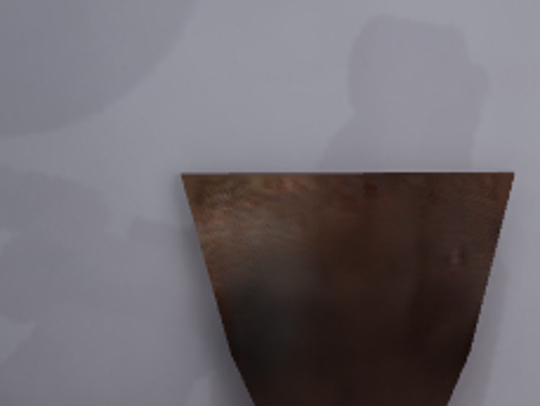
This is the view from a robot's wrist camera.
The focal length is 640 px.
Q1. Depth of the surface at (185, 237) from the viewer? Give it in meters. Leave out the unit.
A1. 0.157

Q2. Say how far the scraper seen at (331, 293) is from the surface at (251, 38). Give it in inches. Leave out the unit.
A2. 2.4

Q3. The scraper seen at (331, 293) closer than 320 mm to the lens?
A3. yes

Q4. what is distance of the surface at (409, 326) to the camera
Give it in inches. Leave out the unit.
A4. 6.0

